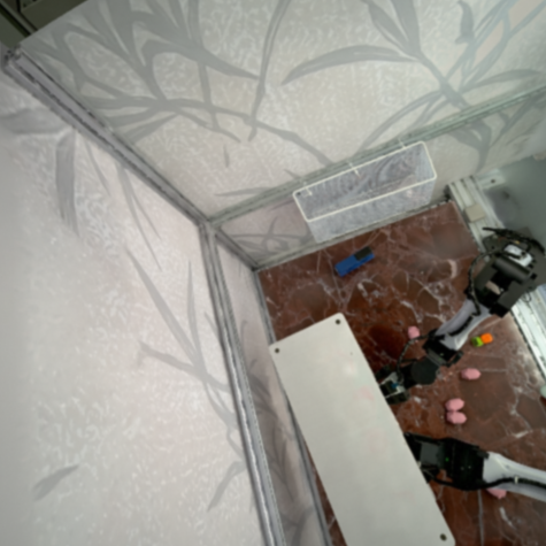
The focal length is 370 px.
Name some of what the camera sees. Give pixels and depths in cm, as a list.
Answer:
- white mesh basket (385, 176): 103.1 cm

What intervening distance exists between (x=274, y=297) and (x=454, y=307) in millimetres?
580

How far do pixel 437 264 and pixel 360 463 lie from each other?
2.233ft

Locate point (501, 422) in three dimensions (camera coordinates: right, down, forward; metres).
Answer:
(0.633, 0.413, 1.001)

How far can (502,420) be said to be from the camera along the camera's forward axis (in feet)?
3.288

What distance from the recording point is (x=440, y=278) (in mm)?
1154

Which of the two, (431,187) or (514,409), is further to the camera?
(514,409)

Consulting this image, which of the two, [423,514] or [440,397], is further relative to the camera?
[440,397]

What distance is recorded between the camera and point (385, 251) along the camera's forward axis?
4.032ft

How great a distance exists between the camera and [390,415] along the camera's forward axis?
0.774 meters

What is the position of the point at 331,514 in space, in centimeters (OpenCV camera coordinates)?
(17.2, 70.2, 105.4)

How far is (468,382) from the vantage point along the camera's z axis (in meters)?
1.051

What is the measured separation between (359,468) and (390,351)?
0.449 meters

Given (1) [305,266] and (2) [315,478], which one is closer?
(2) [315,478]

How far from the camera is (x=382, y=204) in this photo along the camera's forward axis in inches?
37.31

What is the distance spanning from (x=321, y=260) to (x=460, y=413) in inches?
24.55

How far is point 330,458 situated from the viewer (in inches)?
30.79

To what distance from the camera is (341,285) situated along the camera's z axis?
1.238 metres
